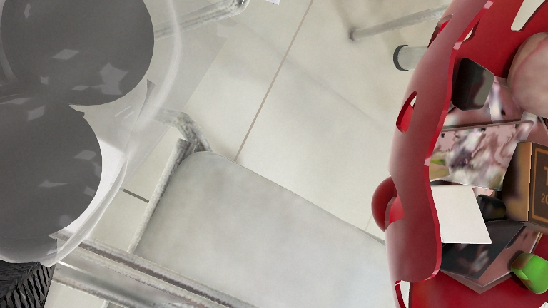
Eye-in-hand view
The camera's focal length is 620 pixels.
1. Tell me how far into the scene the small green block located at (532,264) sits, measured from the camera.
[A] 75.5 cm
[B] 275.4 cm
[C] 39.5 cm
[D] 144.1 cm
C
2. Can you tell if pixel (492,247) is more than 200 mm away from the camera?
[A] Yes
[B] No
A
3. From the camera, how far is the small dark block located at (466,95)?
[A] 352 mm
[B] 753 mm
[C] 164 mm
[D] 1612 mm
A
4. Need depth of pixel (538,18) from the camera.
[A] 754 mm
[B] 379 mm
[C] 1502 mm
B
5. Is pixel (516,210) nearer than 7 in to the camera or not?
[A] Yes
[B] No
B
